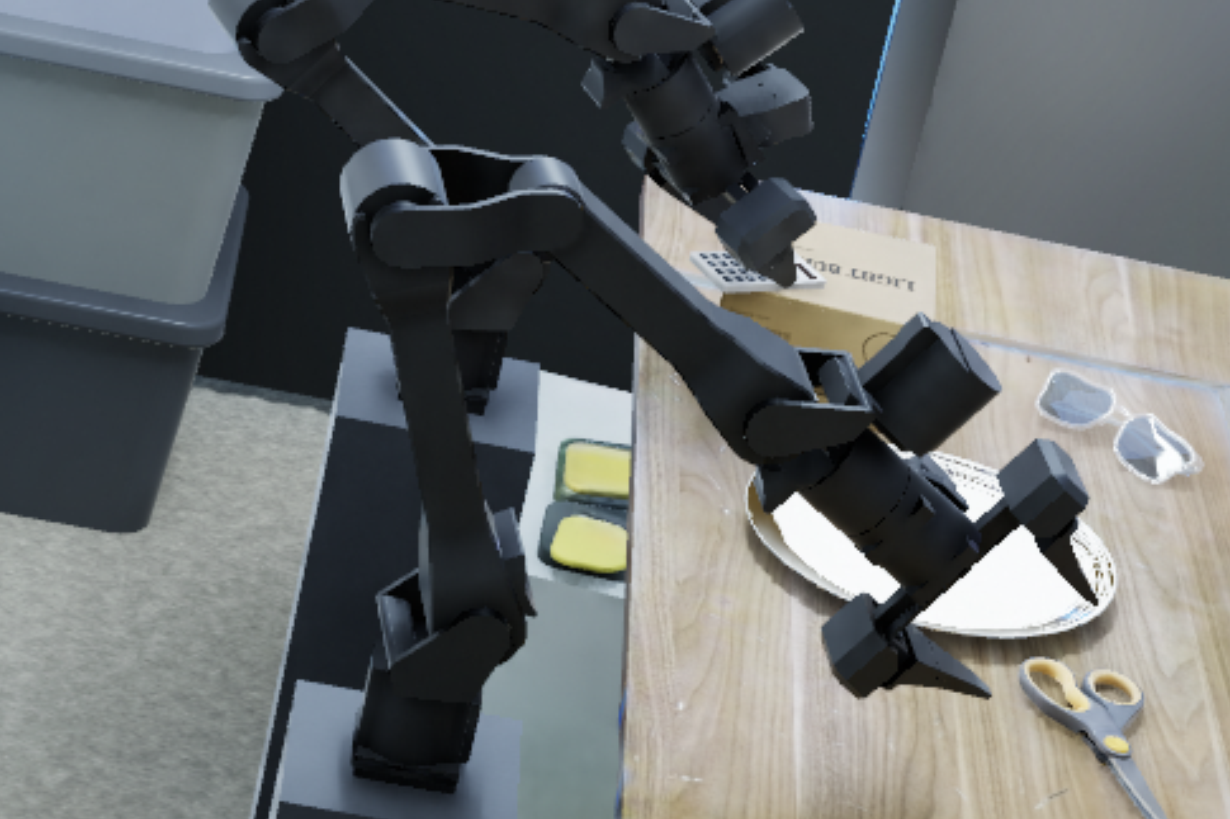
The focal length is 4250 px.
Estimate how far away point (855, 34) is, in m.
4.609
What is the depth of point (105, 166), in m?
4.259
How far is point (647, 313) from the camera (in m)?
2.399
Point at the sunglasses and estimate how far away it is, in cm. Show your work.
Position in the image: (1071, 389)
Endpoints: (1045, 381), (1190, 474)
Apparent span = √((1190 - 1045)² + (474 - 381)²) = 172 px
True span ≈ 13.2 cm
Distance = focal length · true span / apparent span = 4250 · 13.2 / 172 = 326.2 cm
